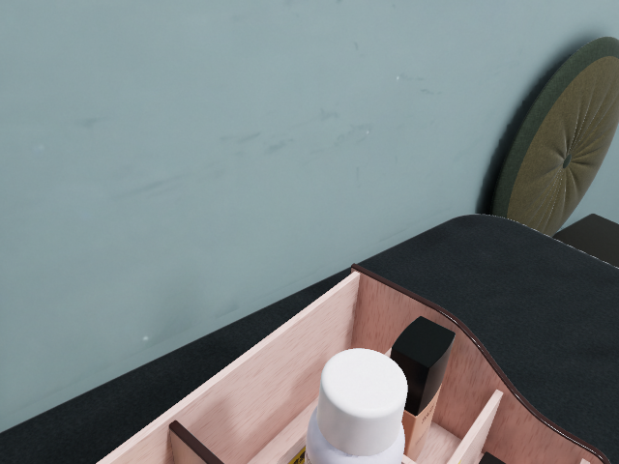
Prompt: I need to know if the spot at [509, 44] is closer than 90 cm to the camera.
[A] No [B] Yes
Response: B

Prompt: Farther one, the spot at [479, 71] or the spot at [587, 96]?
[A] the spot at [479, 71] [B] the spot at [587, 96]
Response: B

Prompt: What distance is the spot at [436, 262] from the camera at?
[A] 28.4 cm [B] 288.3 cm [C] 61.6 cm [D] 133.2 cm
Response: C

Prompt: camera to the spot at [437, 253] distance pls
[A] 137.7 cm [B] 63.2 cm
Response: B

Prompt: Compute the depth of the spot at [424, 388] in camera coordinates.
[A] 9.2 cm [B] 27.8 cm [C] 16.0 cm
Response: B

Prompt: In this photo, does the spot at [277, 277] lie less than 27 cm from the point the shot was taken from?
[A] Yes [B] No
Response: B

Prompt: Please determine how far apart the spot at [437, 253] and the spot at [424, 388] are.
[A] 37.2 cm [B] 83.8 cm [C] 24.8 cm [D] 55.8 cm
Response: A

